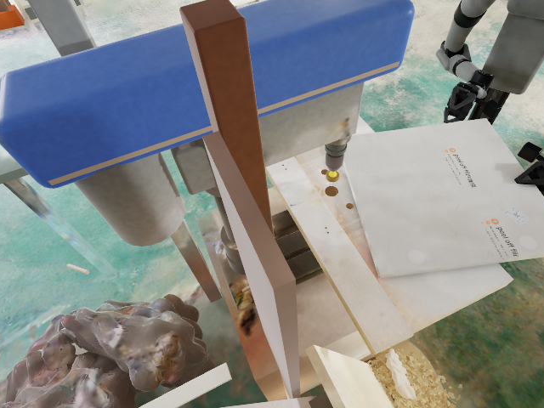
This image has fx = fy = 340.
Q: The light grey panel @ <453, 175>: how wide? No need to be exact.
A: ~0.45 meters.
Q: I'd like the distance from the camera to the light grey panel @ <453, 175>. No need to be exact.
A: ~0.90 meters.
